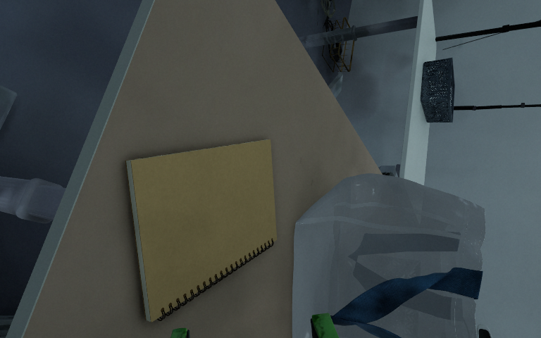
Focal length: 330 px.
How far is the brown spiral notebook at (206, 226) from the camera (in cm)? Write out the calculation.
Real span ~ 14.2 cm
Edges: (197, 149), (214, 284)
Span in pixels = sqrt((214 - 197)**2 + (284 - 149)**2) = 136 px
Depth = focal length * real span / span in pixels = 330 * 14.2 / 136 = 34.5 cm
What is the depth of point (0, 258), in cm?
93.6
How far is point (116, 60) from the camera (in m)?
1.210
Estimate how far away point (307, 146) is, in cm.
54.9
